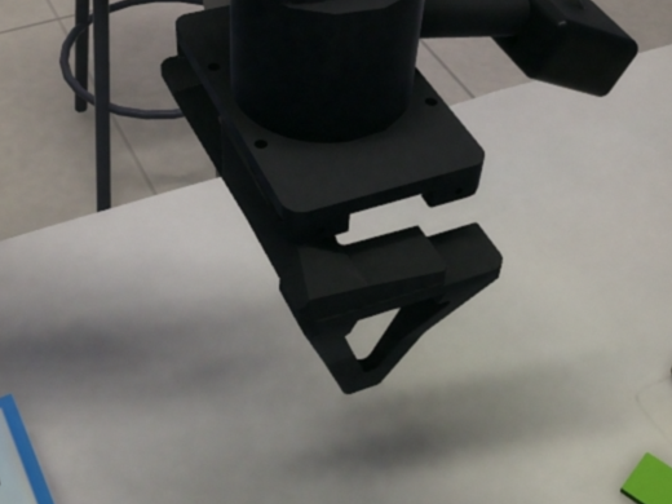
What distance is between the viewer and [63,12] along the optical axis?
2008 millimetres

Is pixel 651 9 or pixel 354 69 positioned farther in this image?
pixel 651 9

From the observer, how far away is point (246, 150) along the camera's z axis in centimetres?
30.9

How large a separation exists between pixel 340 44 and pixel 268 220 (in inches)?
2.32

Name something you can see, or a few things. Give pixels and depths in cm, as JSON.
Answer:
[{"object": "green square", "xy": [659, 491], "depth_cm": 49.4}]

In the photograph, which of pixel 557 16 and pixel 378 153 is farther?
pixel 557 16

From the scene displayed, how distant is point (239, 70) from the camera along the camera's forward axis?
308mm

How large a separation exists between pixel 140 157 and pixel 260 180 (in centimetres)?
147.2

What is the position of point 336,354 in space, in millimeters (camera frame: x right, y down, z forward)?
(0, 33, 334)

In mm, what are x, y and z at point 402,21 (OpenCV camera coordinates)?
(18, -64, 290)

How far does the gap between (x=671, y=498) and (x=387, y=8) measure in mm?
313

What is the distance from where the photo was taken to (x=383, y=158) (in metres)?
0.306

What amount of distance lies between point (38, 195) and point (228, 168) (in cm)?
140.9

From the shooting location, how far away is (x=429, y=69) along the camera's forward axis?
192.8cm

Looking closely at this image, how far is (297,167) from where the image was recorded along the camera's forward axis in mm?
302

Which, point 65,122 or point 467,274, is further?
point 65,122

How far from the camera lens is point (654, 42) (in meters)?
2.013

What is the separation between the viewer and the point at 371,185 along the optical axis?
298 millimetres
